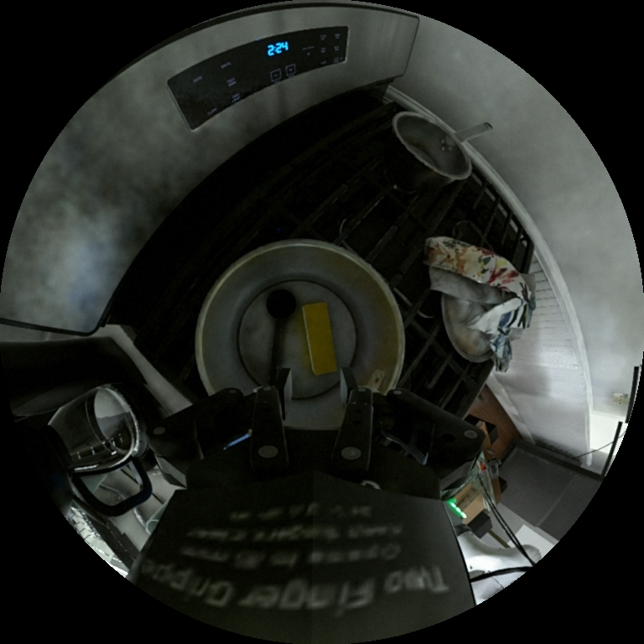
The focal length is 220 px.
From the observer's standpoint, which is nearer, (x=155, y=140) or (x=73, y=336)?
(x=155, y=140)

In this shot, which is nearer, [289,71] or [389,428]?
[389,428]

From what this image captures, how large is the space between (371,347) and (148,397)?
13.42 inches

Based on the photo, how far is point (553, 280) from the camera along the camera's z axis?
1.448ft

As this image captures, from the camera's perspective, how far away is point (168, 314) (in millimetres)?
293

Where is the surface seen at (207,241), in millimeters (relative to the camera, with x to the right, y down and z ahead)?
(-160, -113, 268)

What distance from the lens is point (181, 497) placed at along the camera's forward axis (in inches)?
1.11

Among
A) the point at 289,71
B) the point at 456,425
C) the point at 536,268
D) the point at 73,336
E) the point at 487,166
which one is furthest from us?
the point at 536,268

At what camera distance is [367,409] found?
0.09 m

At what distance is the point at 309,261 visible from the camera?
0.23 m

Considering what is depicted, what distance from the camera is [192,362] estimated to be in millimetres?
263

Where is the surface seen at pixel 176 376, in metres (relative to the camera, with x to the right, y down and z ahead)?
(-0.203, 0.077, 0.259)

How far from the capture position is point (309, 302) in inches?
11.11

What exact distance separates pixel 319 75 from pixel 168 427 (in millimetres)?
389

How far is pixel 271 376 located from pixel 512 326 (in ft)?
1.16

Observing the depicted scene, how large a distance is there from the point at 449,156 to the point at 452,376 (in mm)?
428

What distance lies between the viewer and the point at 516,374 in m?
1.03
